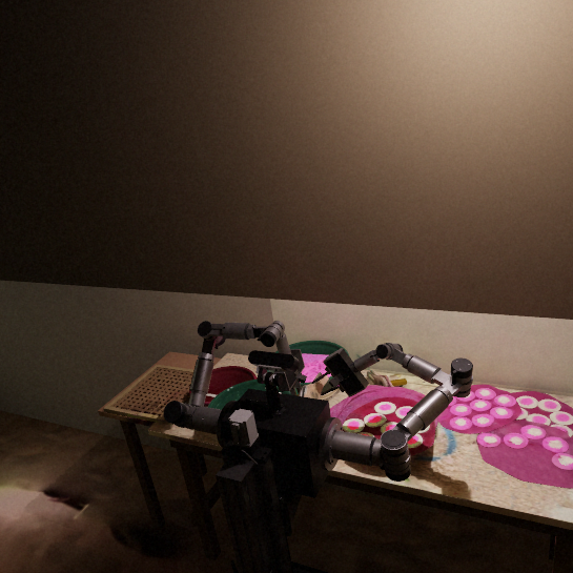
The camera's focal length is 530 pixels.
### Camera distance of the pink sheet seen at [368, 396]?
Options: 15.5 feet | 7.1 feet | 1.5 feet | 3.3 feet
7.1 feet

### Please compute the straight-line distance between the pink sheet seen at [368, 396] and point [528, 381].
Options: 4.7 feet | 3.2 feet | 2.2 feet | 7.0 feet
2.2 feet

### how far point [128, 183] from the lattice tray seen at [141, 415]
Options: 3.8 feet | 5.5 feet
3.8 feet

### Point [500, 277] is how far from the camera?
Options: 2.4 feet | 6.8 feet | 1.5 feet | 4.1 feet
6.8 feet

